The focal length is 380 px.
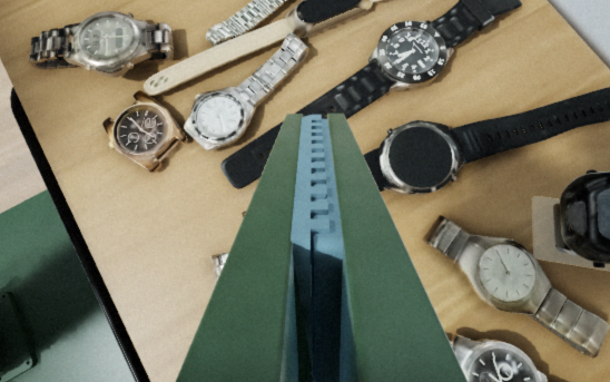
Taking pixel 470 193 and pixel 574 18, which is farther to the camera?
pixel 574 18

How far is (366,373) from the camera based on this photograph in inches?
0.95

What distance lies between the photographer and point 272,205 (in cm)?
4.4

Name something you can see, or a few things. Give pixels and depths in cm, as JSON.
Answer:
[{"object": "silver digital watch", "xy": [102, 51], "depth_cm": 23.8}, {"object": "black strap diver watch", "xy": [395, 67], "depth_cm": 24.0}, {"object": "black round smartwatch", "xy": [442, 154], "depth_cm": 22.5}, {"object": "white dial watch", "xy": [491, 258], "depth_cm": 21.1}, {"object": "black digital watch", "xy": [604, 212], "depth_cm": 16.4}, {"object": "beige fitness band", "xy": [306, 15], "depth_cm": 25.0}]

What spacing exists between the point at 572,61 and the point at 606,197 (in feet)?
0.44

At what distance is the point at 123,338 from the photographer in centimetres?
32.2

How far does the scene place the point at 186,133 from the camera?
248mm

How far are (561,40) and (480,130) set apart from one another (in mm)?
96

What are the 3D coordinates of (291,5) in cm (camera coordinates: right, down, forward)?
(-1.0, -13.3, 26.7)

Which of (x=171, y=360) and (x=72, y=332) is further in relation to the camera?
(x=72, y=332)

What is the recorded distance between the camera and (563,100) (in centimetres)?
24.2

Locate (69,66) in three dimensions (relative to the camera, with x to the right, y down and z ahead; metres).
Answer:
(-0.160, -0.085, 0.257)

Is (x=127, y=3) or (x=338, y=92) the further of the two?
(x=127, y=3)

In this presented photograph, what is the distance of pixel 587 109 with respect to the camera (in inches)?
9.46

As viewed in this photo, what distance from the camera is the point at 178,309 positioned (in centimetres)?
22.3

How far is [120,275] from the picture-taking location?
8.99 inches

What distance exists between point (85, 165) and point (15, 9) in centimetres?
13.5

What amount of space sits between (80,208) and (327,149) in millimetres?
228
